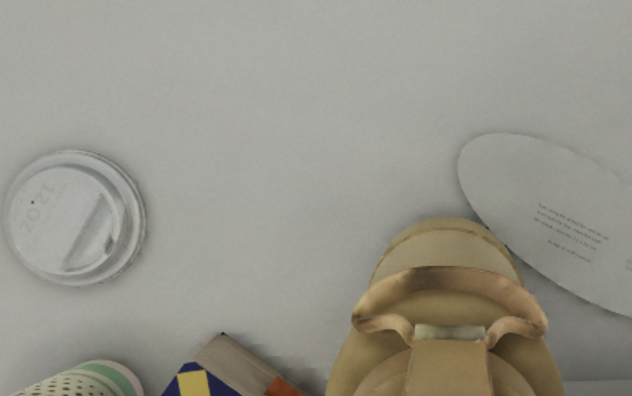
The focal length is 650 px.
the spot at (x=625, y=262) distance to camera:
39.9 cm
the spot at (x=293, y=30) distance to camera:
42.8 cm
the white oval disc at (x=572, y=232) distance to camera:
40.4 cm
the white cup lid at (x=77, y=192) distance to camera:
45.0 cm
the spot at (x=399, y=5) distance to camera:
41.3 cm
